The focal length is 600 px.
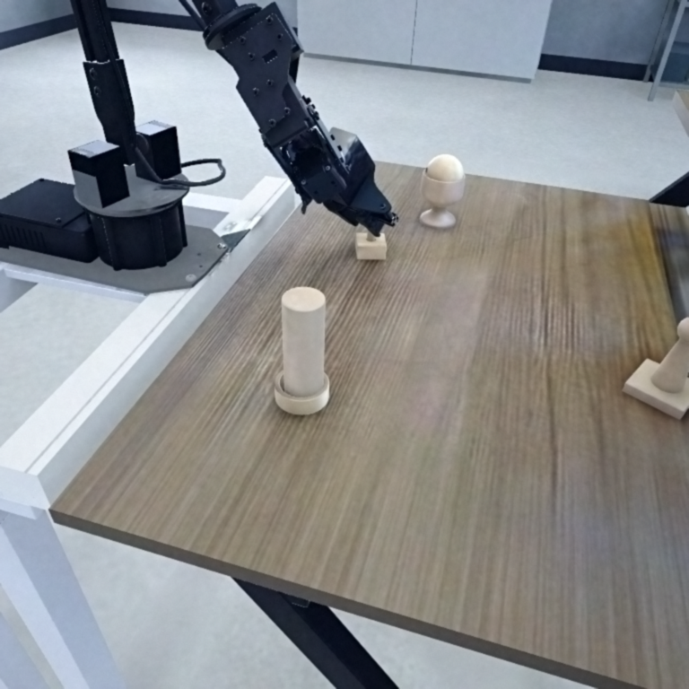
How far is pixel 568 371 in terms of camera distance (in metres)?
0.494

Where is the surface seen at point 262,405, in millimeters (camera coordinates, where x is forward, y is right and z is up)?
(450, -62, -46)

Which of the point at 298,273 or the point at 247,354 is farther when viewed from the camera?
the point at 298,273

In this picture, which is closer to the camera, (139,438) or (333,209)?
(139,438)

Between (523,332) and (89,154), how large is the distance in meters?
0.408

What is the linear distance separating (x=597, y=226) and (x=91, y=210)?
1.807 feet

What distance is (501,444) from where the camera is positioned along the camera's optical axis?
16.85 inches

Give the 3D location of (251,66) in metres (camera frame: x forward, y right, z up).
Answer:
(0.430, -0.066, 0.198)

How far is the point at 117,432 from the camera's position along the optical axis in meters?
0.424

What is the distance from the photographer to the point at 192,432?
427mm

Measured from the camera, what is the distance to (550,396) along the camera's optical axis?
46.9 centimetres

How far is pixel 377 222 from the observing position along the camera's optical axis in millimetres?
559

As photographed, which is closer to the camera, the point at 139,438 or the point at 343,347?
the point at 139,438

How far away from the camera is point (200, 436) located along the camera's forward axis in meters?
0.424

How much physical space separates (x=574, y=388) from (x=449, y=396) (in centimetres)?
10.3

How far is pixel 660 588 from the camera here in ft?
1.132

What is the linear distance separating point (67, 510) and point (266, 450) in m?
0.129
